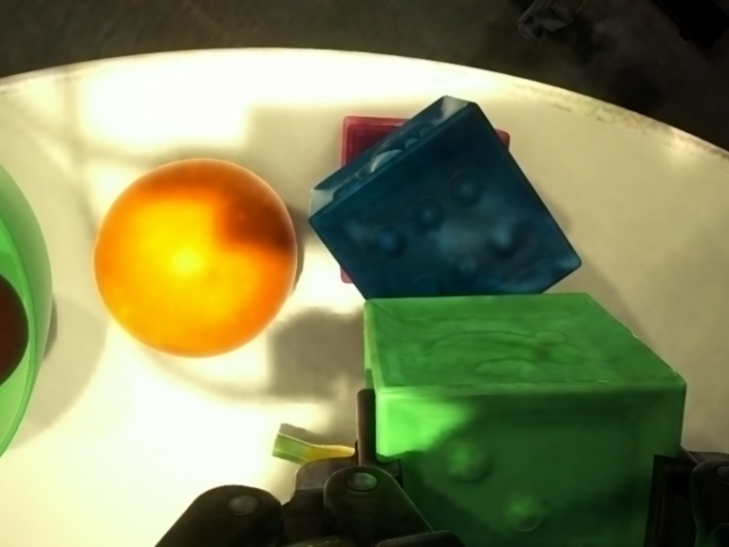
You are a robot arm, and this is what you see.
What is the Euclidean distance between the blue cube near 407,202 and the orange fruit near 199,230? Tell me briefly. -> It's about 0.07 metres.
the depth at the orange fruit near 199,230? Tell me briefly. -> That's 0.24 metres.
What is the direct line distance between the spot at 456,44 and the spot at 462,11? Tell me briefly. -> approx 0.05 metres
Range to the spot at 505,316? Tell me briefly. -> Close to 0.17 metres.
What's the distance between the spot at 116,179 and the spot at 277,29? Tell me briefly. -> Best guess: 1.07 metres.
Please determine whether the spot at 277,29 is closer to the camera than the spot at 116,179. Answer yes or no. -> No.
